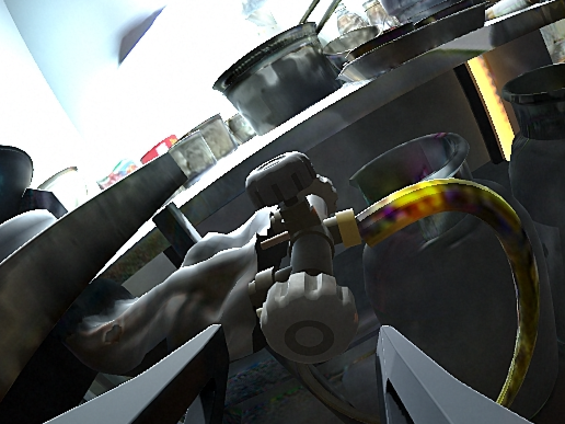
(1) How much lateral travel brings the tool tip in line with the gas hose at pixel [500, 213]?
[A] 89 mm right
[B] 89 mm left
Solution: A
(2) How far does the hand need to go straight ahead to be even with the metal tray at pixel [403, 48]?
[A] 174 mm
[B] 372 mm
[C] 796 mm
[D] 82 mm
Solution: B
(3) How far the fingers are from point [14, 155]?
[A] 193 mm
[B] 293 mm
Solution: B
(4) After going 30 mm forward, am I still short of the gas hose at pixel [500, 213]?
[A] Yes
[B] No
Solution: A
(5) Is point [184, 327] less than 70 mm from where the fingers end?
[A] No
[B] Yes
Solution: B
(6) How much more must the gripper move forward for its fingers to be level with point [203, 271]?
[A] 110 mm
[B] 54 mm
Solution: B
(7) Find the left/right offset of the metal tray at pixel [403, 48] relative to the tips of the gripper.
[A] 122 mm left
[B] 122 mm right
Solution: B
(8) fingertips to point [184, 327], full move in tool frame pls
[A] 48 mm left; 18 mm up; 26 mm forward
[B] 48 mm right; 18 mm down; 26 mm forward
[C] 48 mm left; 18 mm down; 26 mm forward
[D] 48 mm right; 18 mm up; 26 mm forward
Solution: C
